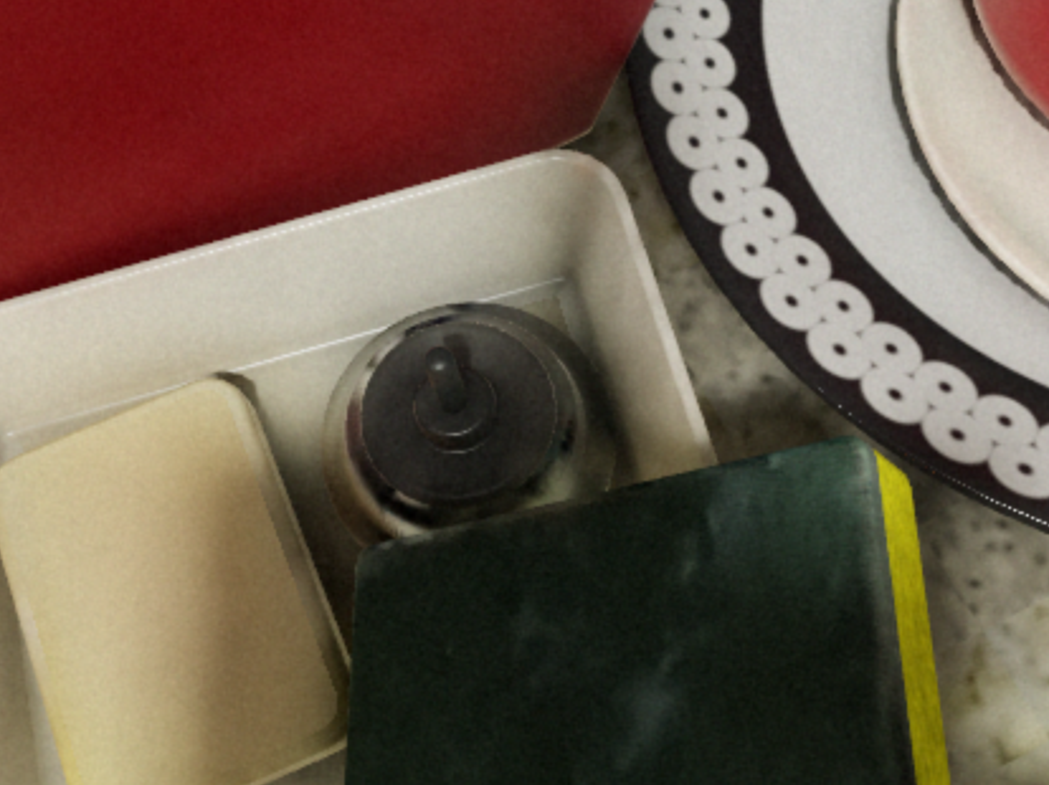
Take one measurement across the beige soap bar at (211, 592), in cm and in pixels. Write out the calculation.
True span ≈ 5.9 cm
Endpoints: (33, 660), (311, 555)
Span in the image = sqrt((311 - 33)^2 + (660 - 555)^2) = 297 px
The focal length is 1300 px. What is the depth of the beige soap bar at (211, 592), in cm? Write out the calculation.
Depth = focal length * true span / span in the image = 1300 * 5.9 / 297 = 25.8 cm
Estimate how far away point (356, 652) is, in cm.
24.9
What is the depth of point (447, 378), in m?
0.238
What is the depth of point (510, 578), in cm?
23.3
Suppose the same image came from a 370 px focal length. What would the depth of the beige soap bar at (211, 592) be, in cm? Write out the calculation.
Depth = focal length * true span / span in the image = 370 * 5.9 / 297 = 7.4 cm
